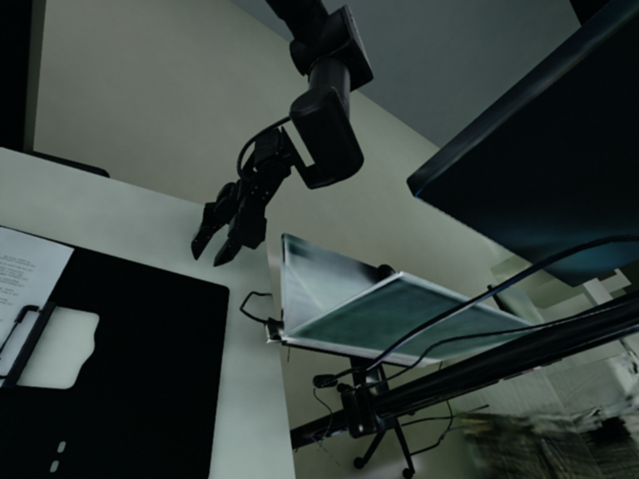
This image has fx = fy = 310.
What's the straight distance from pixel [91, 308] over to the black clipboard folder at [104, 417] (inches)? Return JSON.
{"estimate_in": 6.3}
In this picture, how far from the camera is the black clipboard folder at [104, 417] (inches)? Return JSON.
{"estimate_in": 16.5}
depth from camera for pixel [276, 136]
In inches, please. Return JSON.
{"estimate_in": 18.5}
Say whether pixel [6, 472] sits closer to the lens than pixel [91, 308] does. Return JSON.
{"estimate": true}
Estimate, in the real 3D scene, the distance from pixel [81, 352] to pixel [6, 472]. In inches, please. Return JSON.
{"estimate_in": 5.5}
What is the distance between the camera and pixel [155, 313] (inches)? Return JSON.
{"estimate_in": 21.1}
